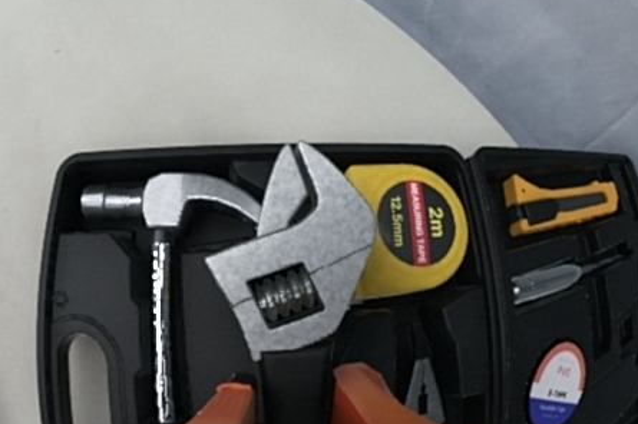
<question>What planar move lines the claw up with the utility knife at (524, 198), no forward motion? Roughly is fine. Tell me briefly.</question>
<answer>Move 5 inches right and 2 inches up.</answer>
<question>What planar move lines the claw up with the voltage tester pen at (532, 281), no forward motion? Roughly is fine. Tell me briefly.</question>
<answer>Move 5 inches right and 1 inch up.</answer>
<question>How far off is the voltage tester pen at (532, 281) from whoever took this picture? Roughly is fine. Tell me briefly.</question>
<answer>5 inches, roughly.</answer>
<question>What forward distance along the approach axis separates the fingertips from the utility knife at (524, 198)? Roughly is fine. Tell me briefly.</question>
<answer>Around 2 inches forward.</answer>
